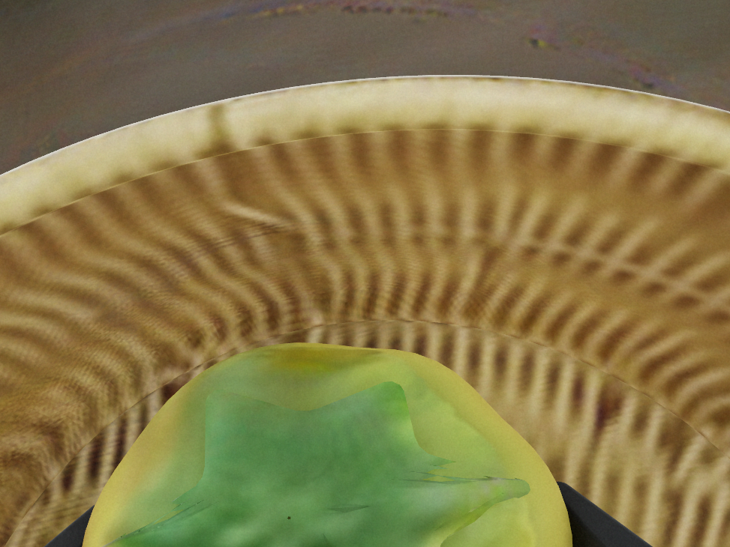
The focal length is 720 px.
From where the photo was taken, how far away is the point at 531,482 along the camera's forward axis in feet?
0.28

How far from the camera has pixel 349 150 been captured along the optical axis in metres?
0.11

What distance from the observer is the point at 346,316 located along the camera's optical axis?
16.7 cm

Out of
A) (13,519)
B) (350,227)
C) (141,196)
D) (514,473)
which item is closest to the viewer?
(514,473)

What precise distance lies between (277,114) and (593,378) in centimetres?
9.9

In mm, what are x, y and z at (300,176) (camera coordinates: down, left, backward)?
(-15, 10, -115)

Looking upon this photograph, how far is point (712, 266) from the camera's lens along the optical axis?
12.3 centimetres

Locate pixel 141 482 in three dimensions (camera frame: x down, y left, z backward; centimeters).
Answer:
(2.5, 2.6, -8.4)

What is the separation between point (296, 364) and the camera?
0.09 metres

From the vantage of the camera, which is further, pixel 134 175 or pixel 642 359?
pixel 642 359

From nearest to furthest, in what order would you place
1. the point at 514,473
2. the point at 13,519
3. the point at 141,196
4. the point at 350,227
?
the point at 514,473 < the point at 141,196 < the point at 350,227 < the point at 13,519

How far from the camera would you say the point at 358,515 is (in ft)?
0.27

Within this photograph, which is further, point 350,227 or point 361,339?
point 361,339

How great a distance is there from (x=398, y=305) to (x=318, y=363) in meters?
0.08

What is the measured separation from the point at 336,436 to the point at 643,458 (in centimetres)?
9.9

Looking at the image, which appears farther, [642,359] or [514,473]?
[642,359]

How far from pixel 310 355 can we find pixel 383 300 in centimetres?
7.3

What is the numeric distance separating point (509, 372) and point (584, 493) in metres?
0.03

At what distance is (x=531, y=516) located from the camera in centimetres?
8.4

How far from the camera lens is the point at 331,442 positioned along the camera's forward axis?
85 millimetres

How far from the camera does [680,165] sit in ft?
0.34

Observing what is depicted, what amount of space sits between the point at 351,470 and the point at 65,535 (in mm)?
42

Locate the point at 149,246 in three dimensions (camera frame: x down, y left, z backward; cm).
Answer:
(-0.5, 3.7, -12.3)
